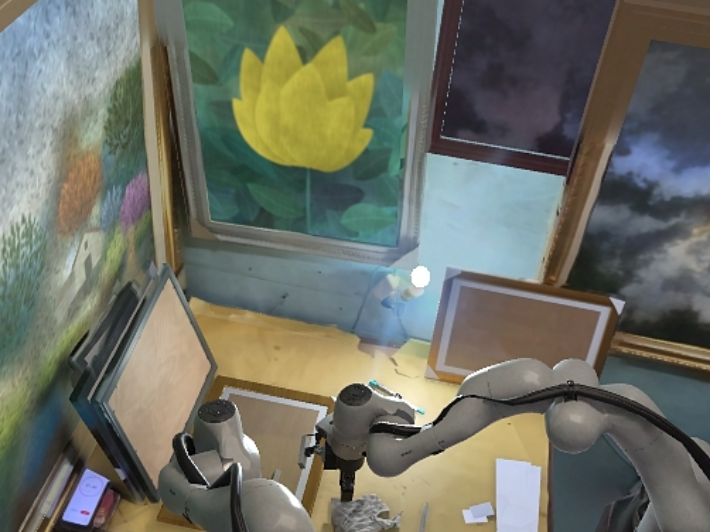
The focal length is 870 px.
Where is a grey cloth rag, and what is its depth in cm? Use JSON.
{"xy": [357, 524], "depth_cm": 207.4}
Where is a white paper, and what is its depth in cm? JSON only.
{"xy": [509, 474], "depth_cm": 223.1}
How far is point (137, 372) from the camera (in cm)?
201.7
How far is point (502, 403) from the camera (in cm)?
172.9
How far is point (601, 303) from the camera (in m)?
2.265
